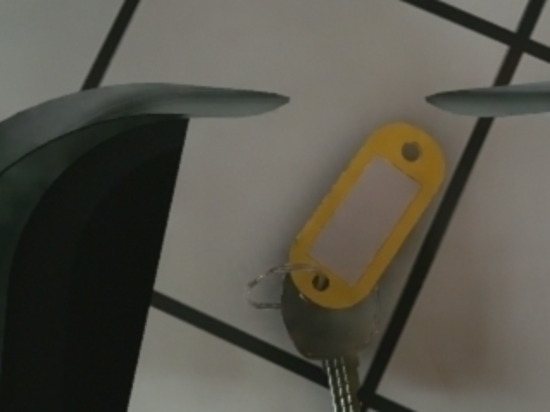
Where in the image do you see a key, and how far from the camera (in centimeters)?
(314, 324), 12.1 centimeters

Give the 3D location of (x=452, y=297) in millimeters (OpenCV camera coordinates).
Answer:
(46, 23, 120)

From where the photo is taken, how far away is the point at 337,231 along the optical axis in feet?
0.390

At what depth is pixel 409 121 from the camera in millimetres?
124

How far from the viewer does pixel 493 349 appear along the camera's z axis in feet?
0.385

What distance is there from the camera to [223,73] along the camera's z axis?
134 millimetres

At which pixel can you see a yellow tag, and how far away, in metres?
[383, 176], 0.120 metres

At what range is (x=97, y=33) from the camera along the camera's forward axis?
14.2cm

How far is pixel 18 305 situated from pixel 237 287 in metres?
0.114

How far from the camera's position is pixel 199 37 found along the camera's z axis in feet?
0.447

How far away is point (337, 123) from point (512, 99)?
0.113 metres

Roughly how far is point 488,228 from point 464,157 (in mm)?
19

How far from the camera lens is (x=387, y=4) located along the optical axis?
0.416 ft

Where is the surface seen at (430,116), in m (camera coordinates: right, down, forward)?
(0.041, -0.024, 0.123)

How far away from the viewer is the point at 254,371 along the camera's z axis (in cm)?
12.9
